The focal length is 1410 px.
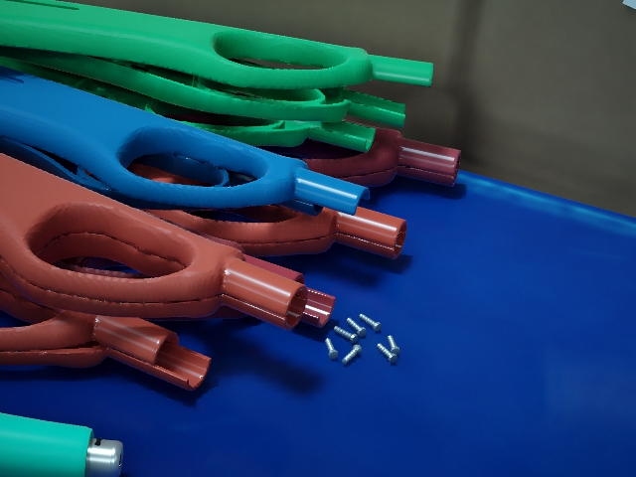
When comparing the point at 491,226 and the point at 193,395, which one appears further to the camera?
the point at 491,226

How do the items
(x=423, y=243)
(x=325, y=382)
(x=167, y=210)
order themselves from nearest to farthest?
(x=325, y=382) < (x=167, y=210) < (x=423, y=243)

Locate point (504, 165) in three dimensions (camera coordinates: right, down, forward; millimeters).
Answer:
(63, -25, 475)

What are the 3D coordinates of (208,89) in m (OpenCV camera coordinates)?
(-0.032, -0.044, 0.416)

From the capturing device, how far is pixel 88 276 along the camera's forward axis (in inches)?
13.48

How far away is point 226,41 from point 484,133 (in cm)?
9.6

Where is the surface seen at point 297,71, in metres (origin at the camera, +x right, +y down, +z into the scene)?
(-0.006, -0.049, 0.415)

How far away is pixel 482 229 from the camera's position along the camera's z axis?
0.440 meters

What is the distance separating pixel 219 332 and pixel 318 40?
0.140m

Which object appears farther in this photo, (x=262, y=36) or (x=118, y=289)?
(x=262, y=36)

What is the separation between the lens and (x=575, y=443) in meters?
0.353

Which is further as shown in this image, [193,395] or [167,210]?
[167,210]

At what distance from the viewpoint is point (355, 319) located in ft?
1.282

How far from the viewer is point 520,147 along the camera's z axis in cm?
47.0

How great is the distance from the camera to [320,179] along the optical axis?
394 millimetres

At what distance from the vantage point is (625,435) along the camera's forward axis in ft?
1.174

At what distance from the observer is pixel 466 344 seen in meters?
0.386

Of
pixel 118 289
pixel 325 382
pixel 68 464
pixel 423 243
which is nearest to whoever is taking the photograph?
pixel 68 464

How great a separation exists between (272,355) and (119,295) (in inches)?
1.96

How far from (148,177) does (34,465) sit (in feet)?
0.400

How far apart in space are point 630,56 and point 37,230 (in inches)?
7.72

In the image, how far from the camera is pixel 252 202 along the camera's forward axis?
0.388 m

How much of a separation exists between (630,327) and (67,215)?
16.1cm
